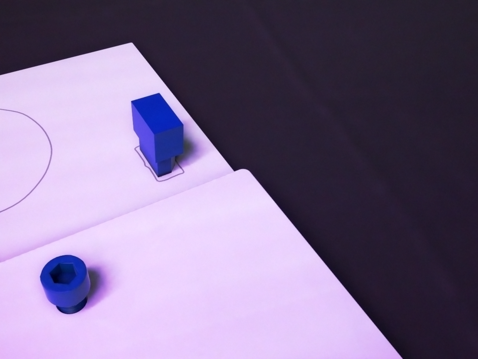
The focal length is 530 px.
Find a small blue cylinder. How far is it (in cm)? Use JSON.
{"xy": [71, 276], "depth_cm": 15.0}
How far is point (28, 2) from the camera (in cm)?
29.9
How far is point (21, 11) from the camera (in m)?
0.292
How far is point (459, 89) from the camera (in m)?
0.276
